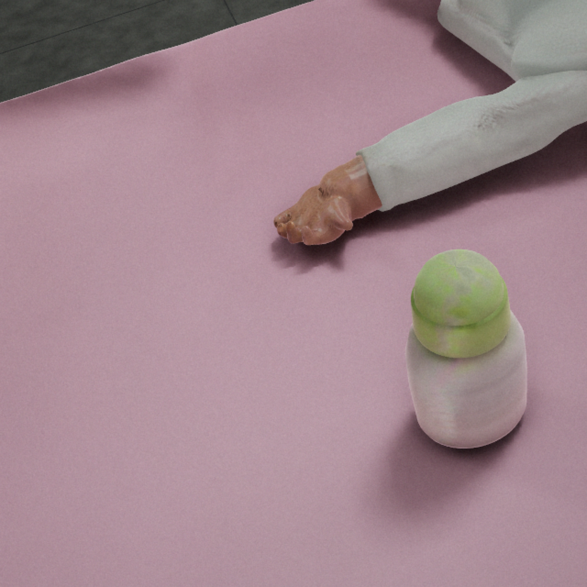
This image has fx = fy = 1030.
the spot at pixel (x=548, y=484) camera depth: 46.4 cm.
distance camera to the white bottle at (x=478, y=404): 45.8 cm.
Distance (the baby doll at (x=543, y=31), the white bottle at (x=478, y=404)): 26.3 cm.
